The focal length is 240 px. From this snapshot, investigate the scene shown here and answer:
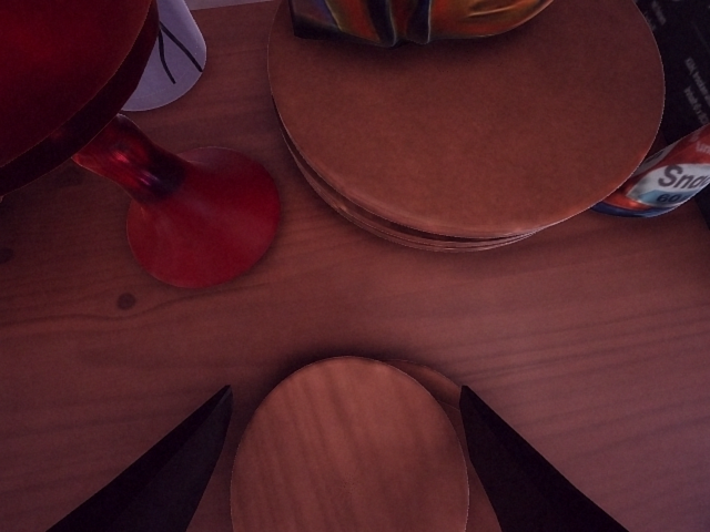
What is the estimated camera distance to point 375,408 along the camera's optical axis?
9.5 cm

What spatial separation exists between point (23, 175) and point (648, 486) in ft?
0.735

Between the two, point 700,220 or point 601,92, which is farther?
point 700,220

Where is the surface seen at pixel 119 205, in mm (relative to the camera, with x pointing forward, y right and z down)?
(133, -128, -33)

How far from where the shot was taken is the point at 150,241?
0.378 feet

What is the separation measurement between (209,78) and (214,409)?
0.184 meters

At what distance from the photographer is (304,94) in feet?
0.364

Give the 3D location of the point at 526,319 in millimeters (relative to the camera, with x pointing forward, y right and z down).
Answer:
(121, 85, 27)

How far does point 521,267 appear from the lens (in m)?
0.127

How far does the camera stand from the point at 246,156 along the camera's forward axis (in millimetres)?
134

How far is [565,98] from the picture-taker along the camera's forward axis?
0.112 metres

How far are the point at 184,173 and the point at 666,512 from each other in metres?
0.244

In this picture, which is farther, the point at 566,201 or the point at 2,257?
the point at 2,257

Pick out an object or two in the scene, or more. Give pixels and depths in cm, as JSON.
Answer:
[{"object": "round brown trivet", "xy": [445, 105], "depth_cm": 11.1}]

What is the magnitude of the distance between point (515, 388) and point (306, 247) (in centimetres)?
12.1

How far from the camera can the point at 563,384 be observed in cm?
11.5

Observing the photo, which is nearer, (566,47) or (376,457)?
(376,457)

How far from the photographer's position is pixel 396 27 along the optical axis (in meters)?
0.103
